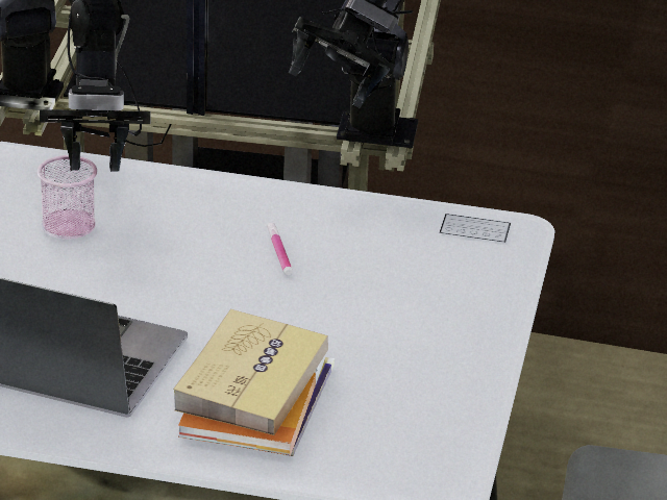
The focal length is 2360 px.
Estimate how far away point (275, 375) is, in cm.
310.3
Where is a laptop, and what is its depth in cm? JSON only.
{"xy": [94, 345], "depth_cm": 303.7}
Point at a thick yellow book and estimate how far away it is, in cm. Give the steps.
Pixel: (248, 347)
Opposite edges: (196, 358), (304, 387)
Apparent size = √((304 - 196)² + (387 - 358)²) = 112 px
Actual size ≈ 14.8 cm
Distance from the camera = focal length · actual size / apparent size = 2360 · 14.8 / 112 = 311.9 cm
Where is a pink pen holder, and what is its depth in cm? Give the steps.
Pixel: (52, 221)
Opposite edges: (41, 197), (93, 197)
Apparent size = 93 - 41 = 52 px
Actual size ≈ 7.6 cm
Distance from the camera = focal length · actual size / apparent size = 2360 · 7.6 / 52 = 344.9 cm
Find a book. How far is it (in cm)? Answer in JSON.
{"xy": [252, 438], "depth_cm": 303.5}
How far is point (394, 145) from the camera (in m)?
3.78
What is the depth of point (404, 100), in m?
3.92
